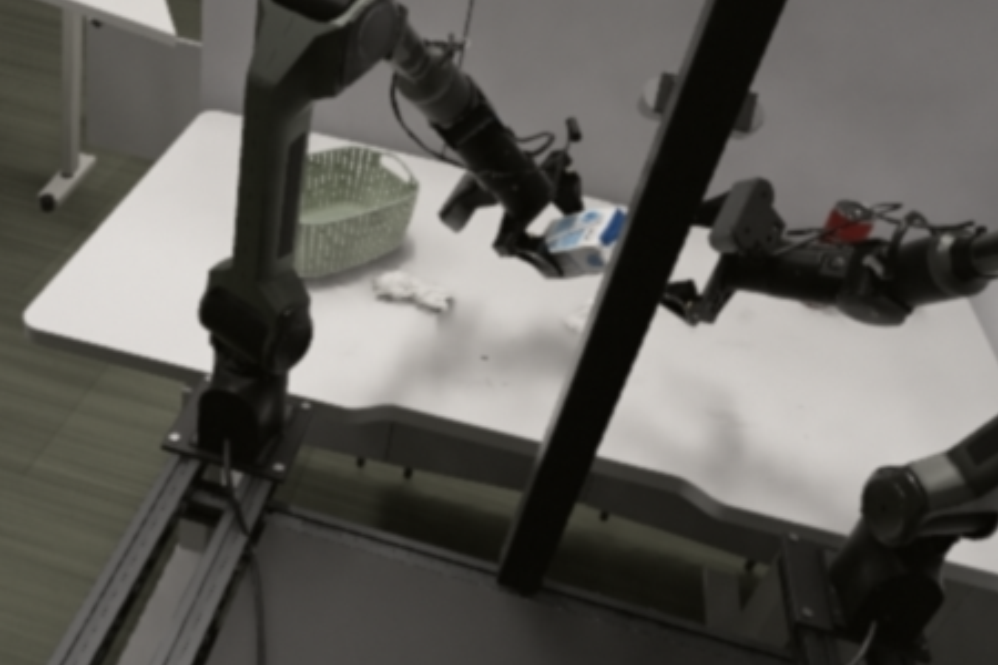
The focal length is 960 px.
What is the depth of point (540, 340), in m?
1.188
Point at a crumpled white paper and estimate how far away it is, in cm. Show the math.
Location: (435, 304)
Endpoints: (373, 278), (447, 301)
Size in pixels = sqrt((447 - 373)^2 + (301 - 278)^2) = 77 px
True size ≈ 9.8 cm
Depth = focal length * true size / size in pixels = 960 * 9.8 / 77 = 122.2 cm
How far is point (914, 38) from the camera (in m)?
1.253
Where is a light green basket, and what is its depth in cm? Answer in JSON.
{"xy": [347, 236], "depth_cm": 119.0}
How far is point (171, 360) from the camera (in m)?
1.065
